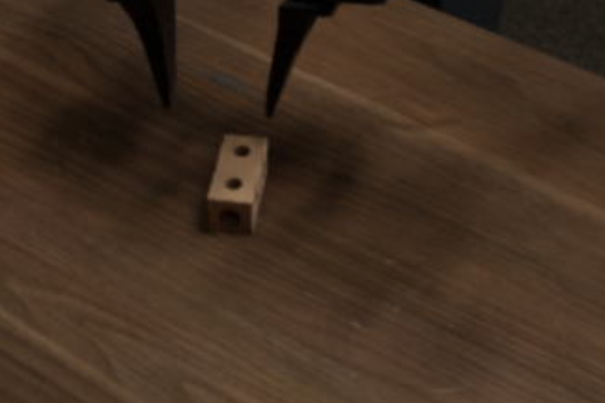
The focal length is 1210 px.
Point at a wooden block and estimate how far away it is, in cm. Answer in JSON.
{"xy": [234, 208], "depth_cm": 69.7}
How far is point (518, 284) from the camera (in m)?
0.67
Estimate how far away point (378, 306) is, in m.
0.67
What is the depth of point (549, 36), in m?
2.09
